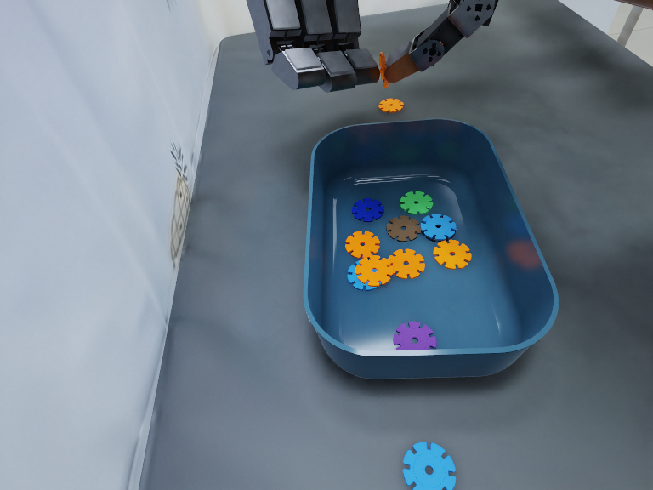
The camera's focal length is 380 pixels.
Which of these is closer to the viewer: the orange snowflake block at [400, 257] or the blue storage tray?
blue storage tray

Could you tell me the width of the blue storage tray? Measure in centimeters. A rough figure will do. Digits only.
16

